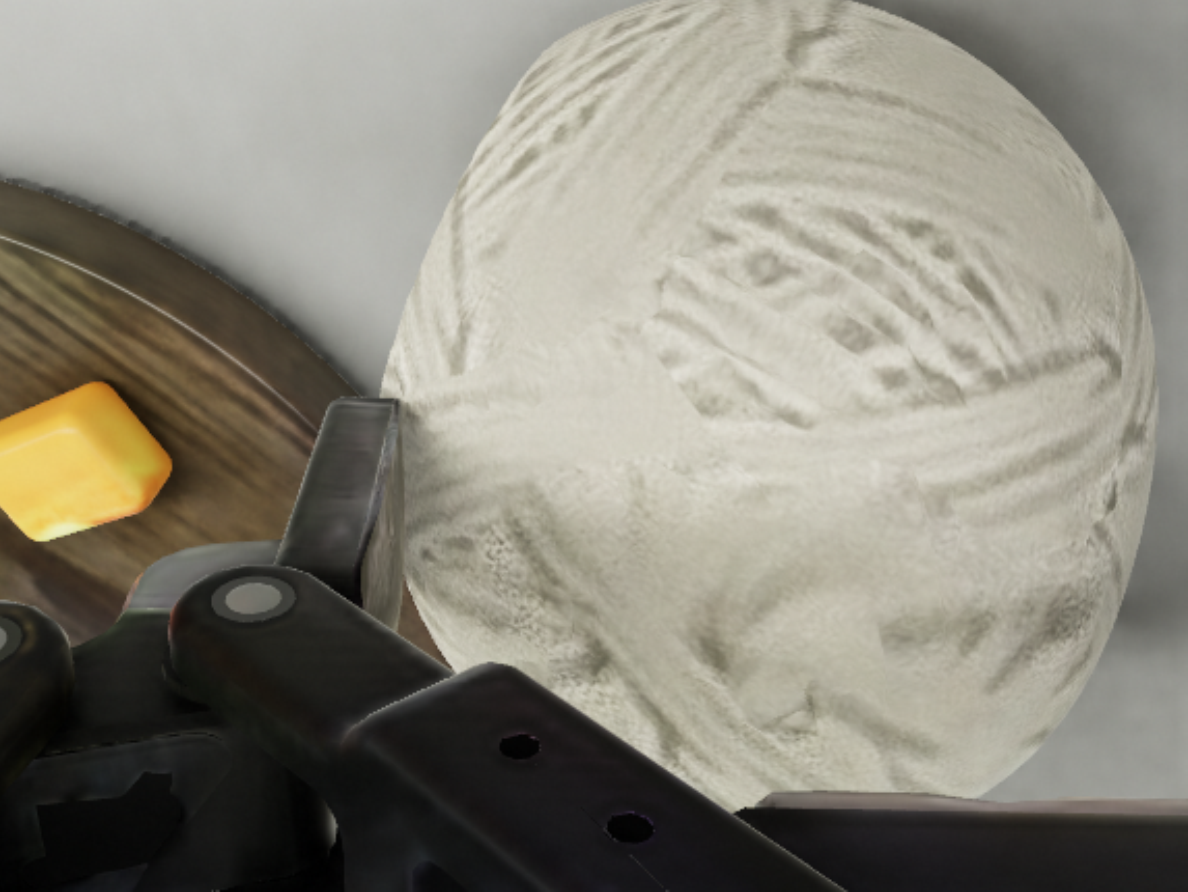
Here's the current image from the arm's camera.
Operator: Find the distance between the small orange toy and the camera.
Options: 19.6 centimetres | 9.3 centimetres
Robot: 19.6 centimetres
Operator: Width of the small orange toy please.
Options: 0.2 centimetres | 1.0 centimetres | 2.2 centimetres | 0.5 centimetres
Robot: 2.2 centimetres
